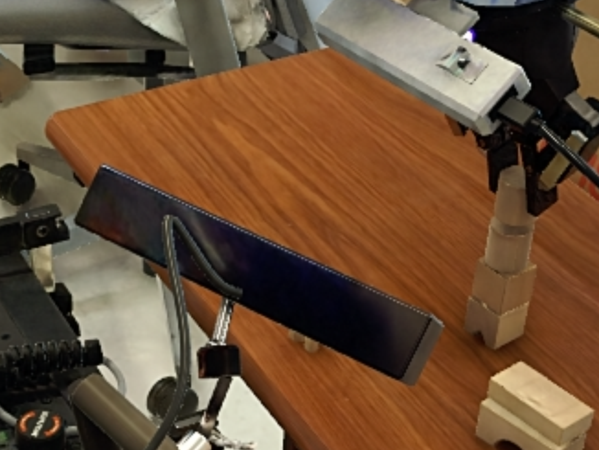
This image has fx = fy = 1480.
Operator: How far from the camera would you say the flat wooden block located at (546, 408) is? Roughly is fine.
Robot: about 92 centimeters
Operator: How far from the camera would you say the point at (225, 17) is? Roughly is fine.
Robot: about 179 centimeters
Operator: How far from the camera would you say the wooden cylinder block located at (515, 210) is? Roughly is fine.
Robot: about 98 centimeters
